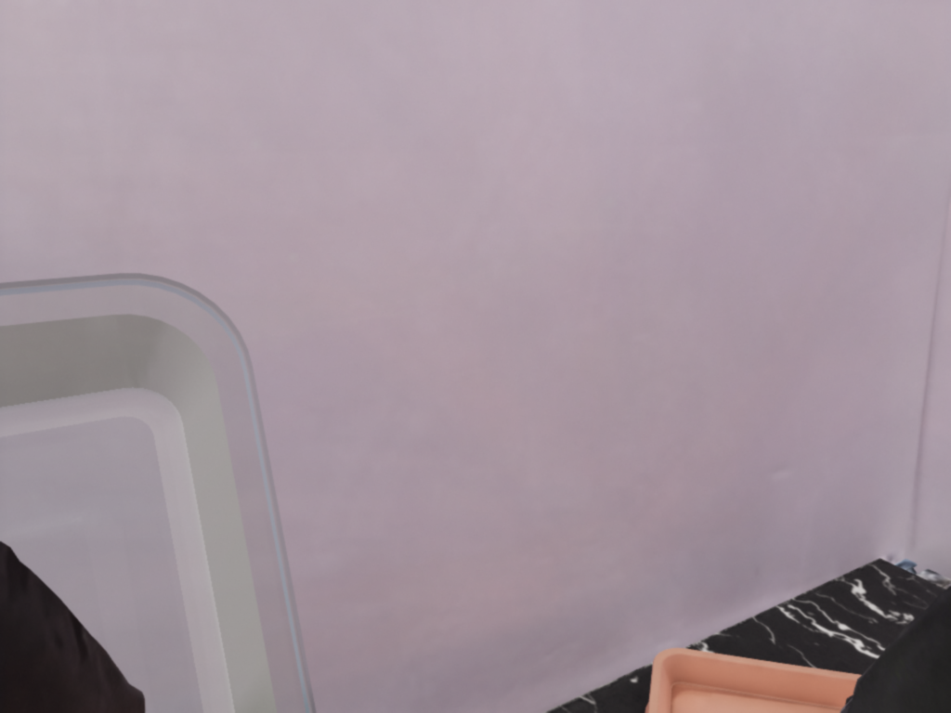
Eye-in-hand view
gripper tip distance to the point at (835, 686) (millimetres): 443
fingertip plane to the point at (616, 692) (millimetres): 406
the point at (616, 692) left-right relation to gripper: right
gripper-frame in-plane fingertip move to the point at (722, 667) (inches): right by 6.1, then down by 5.5
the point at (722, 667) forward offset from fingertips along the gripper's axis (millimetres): 375
